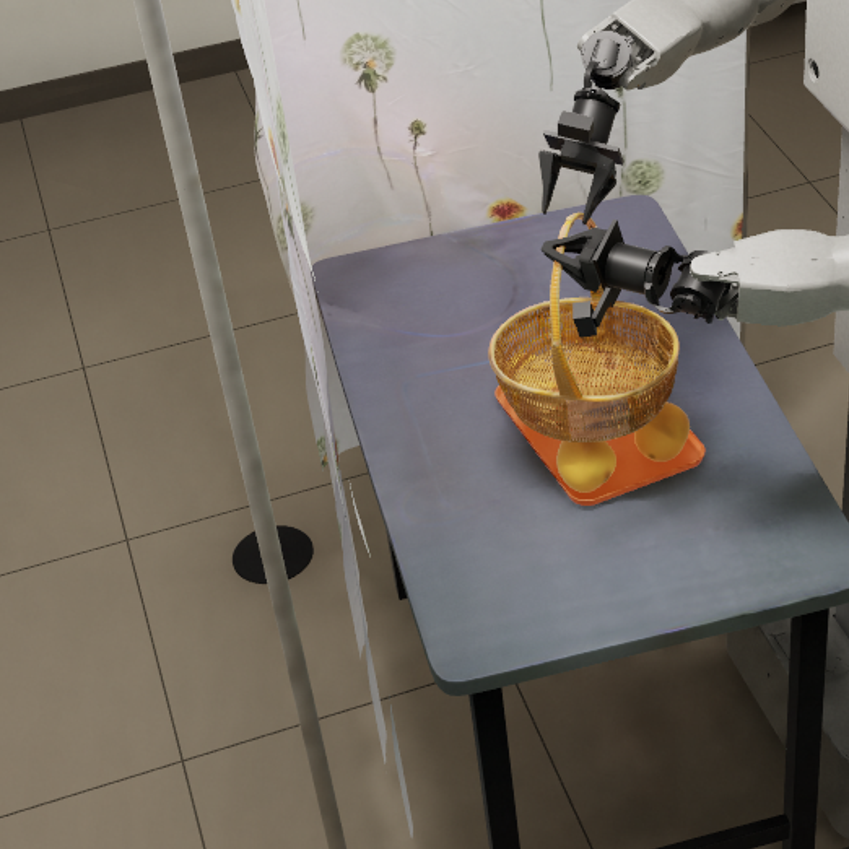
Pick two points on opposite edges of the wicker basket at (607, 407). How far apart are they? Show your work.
Physical size ≈ 26.4 cm
Opposite edges: (503, 323), (663, 407)
Size in the image = √((663 - 503)² + (407 - 323)²) = 181 px
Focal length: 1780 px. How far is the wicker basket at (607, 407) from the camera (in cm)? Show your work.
Depth = focal length · physical size / size in the image = 1780 · 26.4 / 181 = 259.6 cm
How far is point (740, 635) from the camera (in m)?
3.060
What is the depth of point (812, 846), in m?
2.753
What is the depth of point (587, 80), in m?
2.311
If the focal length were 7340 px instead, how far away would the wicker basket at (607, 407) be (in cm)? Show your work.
Depth = focal length · physical size / size in the image = 7340 · 26.4 / 181 = 1070.6 cm
